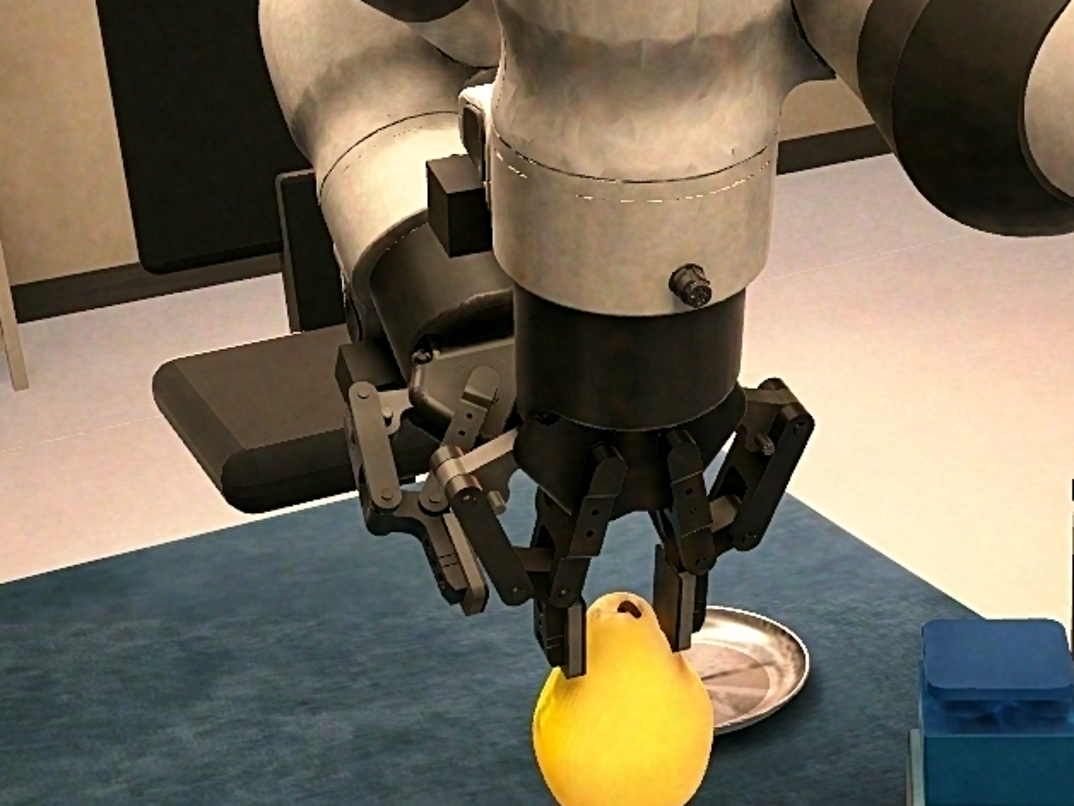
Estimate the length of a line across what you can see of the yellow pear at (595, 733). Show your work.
Physical span ≈ 6.8 cm
Edge pixels: (542, 770), (692, 667)
Apparent span = sqrt((692 - 542)^2 + (770 - 667)^2) = 182 px
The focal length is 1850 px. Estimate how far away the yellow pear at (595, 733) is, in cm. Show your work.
Depth = focal length * physical span / apparent span = 1850 * 6.8 / 182 = 69.1 cm
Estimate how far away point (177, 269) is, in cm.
219.8
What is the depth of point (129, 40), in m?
2.092
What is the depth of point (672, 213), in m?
0.534
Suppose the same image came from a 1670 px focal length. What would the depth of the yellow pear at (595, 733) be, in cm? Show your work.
Depth = focal length * physical span / apparent span = 1670 * 6.8 / 182 = 62.4 cm
